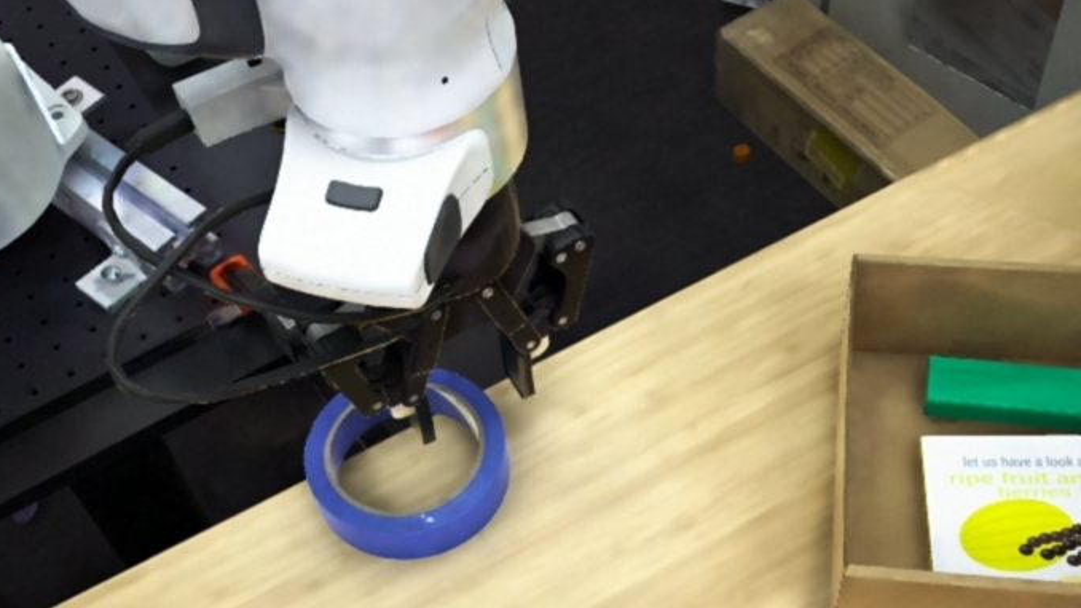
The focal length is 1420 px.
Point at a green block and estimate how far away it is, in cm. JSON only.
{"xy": [989, 390], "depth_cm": 69.5}
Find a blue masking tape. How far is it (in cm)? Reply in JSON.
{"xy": [383, 536], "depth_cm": 68.9}
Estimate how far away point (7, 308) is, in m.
0.93
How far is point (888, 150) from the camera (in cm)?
174.9
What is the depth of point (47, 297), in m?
0.93
